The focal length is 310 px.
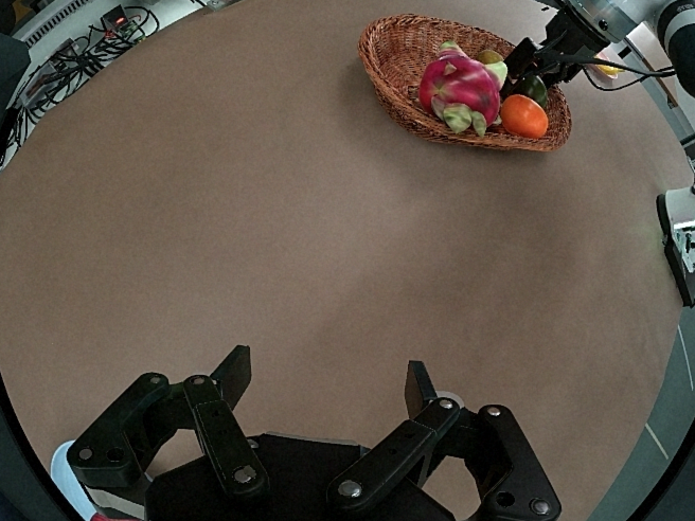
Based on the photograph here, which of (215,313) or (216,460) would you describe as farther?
(215,313)

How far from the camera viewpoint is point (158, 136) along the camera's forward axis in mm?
324

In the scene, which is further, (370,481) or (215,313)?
(215,313)

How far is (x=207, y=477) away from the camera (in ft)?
0.201

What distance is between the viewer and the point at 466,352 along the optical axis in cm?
32.7

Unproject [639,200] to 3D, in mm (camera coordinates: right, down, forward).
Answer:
(663, -146, 462)

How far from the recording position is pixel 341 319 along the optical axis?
314 millimetres

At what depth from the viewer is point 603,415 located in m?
0.341

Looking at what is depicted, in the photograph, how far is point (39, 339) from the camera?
0.244 metres

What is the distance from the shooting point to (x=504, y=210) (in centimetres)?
37.6

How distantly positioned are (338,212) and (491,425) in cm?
27.9

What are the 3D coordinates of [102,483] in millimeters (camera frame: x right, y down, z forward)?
(-69, 61, 49)

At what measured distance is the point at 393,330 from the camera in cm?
31.9

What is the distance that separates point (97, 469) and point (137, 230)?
0.318m

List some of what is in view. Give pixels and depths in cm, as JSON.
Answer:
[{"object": "orange fruit", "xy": [514, 109], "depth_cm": 33.5}, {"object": "pink dragon fruit", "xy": [460, 107], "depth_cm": 27.9}]

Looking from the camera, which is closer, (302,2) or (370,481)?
(370,481)

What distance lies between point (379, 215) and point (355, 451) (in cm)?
28.7

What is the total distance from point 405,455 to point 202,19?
0.628 m
